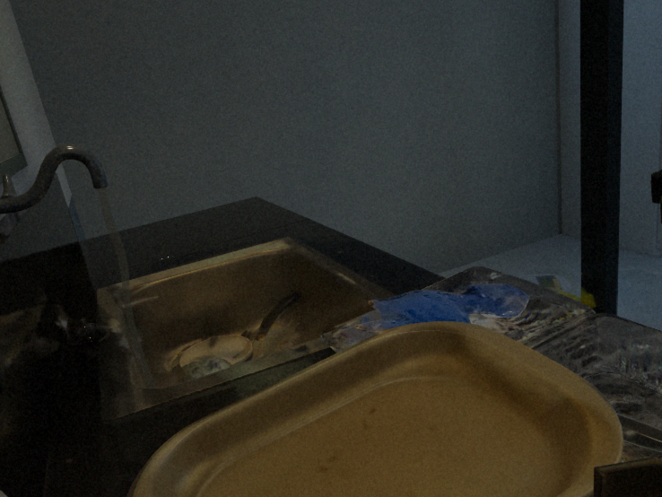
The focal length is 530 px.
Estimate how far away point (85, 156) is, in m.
0.722
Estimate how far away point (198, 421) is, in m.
0.453
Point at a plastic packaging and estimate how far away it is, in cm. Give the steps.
Pixel: (515, 303)
Endpoints: (379, 313), (529, 297)
Span in the image = √((529 − 379)² + (313 − 297)²) = 151 px
Physical span ≈ 15.2 cm
Depth = focal length × physical span ÷ span in the image = 530 × 15.2 ÷ 151 = 53.4 cm
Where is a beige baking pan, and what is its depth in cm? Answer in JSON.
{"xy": [492, 459], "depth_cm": 36.5}
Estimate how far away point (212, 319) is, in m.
1.063
